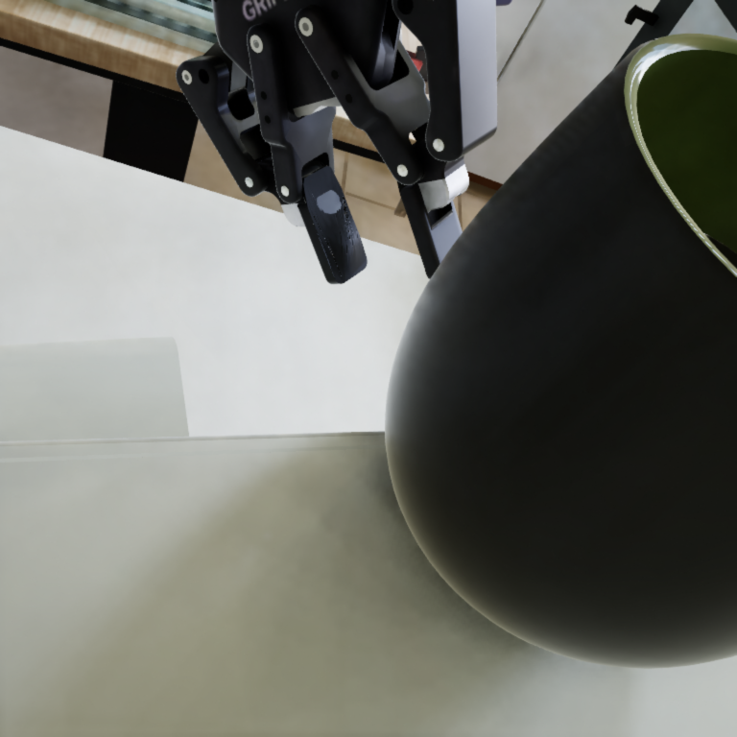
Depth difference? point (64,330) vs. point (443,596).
about 36.1 cm
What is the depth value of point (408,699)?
about 16.9 cm
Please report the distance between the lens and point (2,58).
about 176.3 cm
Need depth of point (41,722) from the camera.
about 14.2 cm
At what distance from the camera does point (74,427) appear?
about 17.8 cm
